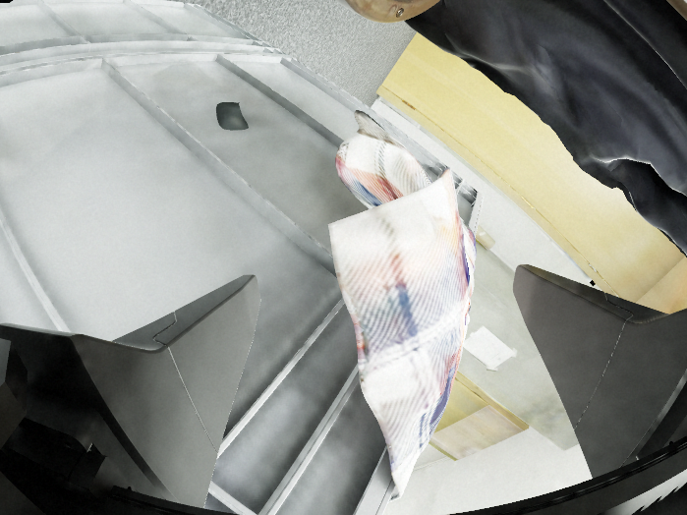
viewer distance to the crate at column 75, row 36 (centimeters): 24.9
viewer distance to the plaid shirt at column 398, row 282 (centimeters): 12.3
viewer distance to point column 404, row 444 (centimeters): 13.2
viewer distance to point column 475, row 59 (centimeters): 31.3
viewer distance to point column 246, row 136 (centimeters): 30.0
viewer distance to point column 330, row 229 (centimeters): 11.9
